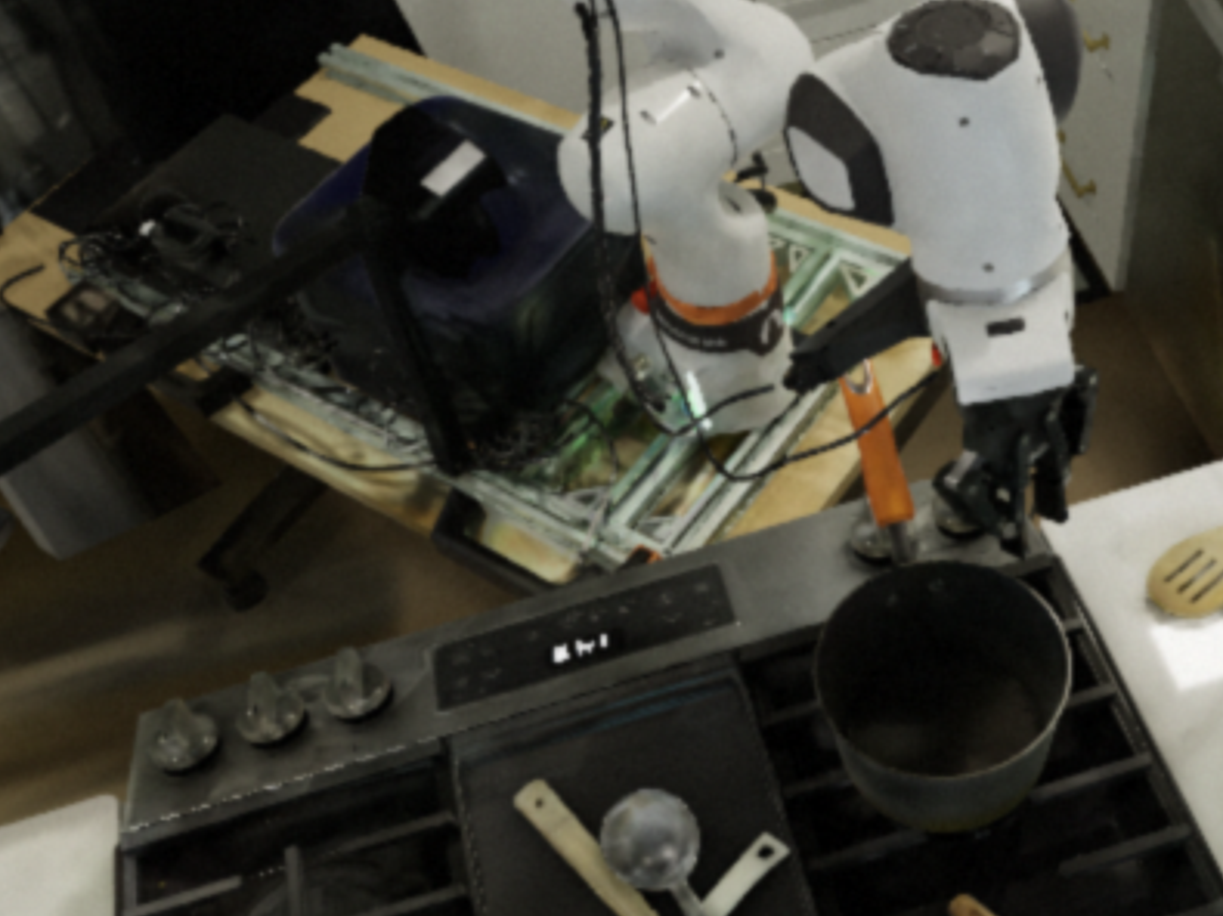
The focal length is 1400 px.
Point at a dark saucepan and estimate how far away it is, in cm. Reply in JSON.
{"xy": [902, 654], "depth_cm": 104.9}
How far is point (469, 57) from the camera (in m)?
2.190
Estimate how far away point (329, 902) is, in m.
1.044
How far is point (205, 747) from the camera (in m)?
1.113
